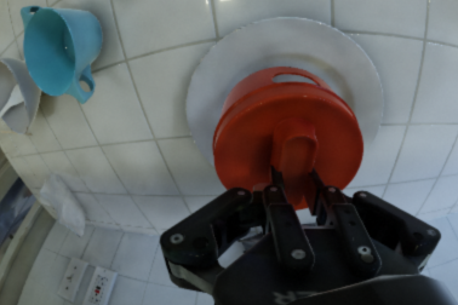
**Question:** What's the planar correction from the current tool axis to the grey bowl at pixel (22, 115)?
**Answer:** Left: 41.4 cm, up: 6.5 cm

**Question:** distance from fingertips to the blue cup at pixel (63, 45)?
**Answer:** 31.0 cm

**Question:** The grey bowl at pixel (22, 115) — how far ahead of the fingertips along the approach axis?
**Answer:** 6.6 cm

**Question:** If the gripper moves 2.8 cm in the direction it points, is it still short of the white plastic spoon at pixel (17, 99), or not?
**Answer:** Yes

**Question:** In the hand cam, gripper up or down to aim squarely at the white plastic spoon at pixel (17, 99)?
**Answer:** Up

